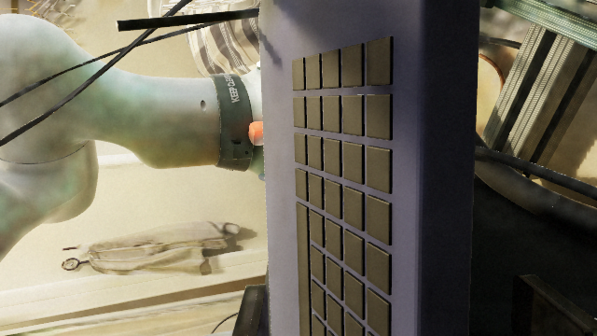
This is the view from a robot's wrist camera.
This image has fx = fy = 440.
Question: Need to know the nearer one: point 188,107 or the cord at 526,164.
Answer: the cord at 526,164

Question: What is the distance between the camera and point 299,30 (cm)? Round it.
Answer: 22 cm

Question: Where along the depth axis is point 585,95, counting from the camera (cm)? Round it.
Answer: 30 cm

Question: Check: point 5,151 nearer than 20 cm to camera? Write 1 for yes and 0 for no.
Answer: 0

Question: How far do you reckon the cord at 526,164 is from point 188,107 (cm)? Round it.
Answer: 35 cm

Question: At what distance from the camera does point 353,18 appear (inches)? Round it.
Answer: 7 in

